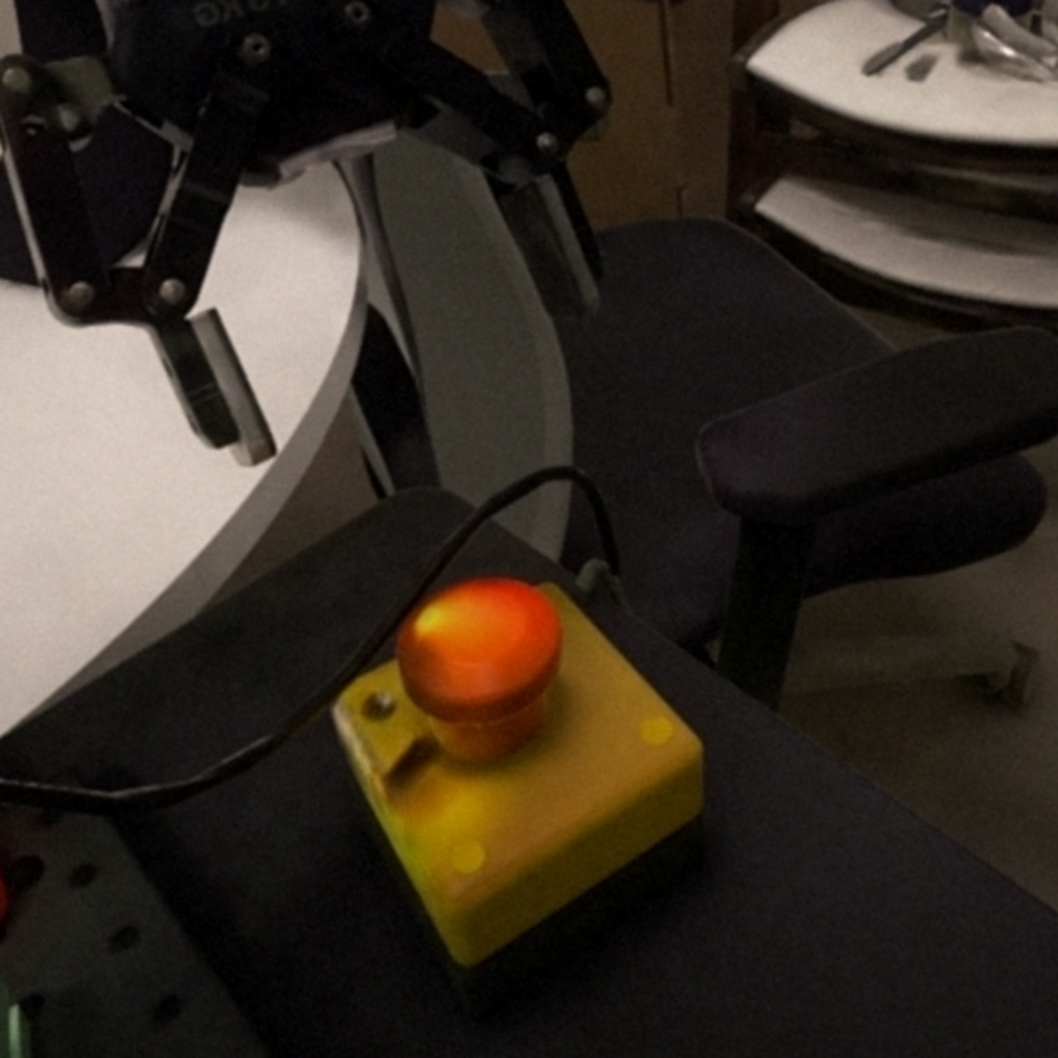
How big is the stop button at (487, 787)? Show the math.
Real size ≈ 8.2 cm
Endpoints: (384, 860), (642, 678)
Size in the image = √((642 - 384)² + (860 - 678)²) = 316 px
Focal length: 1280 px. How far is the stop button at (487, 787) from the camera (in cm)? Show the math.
Distance = focal length · real size / size in the image = 1280 · 8.2 / 316 = 33.2 cm
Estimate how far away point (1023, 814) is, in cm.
120.6
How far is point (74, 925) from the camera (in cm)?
33.2
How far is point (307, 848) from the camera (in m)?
0.353
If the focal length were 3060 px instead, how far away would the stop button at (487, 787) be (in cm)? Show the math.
Distance = focal length · real size / size in the image = 3060 · 8.2 / 316 = 79.4 cm
